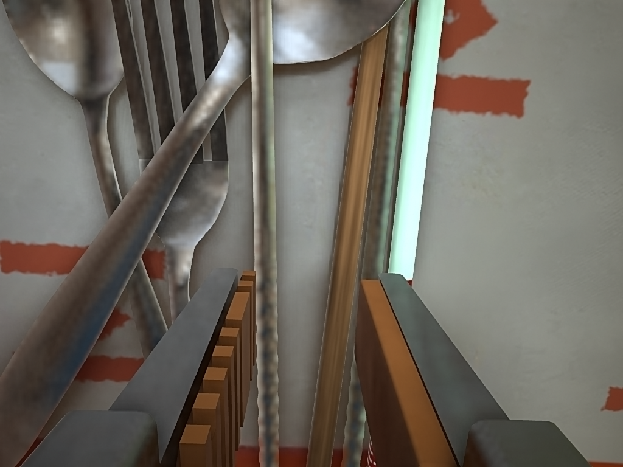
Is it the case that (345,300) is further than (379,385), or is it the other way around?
(345,300)

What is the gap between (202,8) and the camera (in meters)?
0.09

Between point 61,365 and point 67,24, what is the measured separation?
81 mm

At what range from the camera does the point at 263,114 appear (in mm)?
89

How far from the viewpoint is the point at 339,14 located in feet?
0.30

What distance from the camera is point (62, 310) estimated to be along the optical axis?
102 mm

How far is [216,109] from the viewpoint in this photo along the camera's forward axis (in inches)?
3.45

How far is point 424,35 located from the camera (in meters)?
0.09

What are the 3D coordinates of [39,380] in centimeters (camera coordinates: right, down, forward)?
(-6.9, 3.7, 10.8)

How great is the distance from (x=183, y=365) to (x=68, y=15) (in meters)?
0.09

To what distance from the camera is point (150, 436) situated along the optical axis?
0.03m

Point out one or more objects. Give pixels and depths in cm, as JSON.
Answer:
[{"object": "steel chopstick", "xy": [260, 178], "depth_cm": 9.3}, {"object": "brown wooden chopstick", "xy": [327, 429], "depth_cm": 11.8}, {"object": "large steel spoon", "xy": [135, 223], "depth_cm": 9.4}]

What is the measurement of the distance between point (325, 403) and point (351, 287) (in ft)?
0.11

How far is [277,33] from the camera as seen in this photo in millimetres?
92

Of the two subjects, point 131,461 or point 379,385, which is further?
point 379,385

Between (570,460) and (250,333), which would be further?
(250,333)

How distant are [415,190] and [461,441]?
73mm

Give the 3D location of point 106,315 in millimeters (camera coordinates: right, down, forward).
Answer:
(-49, 20, 103)
